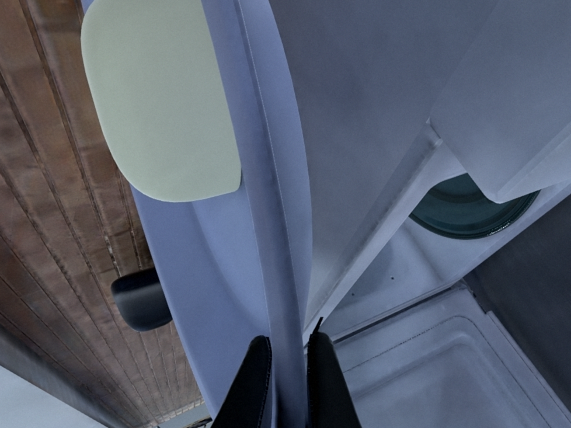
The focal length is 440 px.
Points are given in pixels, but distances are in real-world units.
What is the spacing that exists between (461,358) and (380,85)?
39.1 cm

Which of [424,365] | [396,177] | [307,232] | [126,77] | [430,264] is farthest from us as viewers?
[430,264]

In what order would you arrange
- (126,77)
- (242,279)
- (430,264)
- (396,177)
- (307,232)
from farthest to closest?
(430,264) → (242,279) → (396,177) → (126,77) → (307,232)

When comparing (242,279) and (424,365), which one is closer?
(242,279)

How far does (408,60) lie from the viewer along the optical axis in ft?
0.445

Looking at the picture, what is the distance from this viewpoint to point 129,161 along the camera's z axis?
14.3cm

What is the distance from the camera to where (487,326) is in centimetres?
47.1

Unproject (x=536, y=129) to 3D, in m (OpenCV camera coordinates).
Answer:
(0.059, -0.020, 0.104)

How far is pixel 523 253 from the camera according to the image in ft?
1.457

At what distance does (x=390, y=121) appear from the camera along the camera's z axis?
0.152m

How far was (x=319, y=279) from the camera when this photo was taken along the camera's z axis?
9.87 inches

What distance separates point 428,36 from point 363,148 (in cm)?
5.4

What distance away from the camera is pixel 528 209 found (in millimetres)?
362

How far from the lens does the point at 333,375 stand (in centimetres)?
8.4

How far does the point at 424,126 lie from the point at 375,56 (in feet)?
0.101

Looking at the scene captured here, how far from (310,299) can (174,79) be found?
175 mm

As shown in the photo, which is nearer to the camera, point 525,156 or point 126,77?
point 525,156

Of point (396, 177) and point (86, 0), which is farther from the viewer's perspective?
point (86, 0)

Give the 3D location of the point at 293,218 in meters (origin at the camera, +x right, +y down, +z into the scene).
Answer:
(0.002, 0.001, 0.088)

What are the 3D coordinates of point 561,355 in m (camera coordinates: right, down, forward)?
(0.274, 0.140, 0.439)

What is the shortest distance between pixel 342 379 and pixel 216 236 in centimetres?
15.0

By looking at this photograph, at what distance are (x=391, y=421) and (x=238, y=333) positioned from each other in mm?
274

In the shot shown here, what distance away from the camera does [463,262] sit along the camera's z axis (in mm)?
447
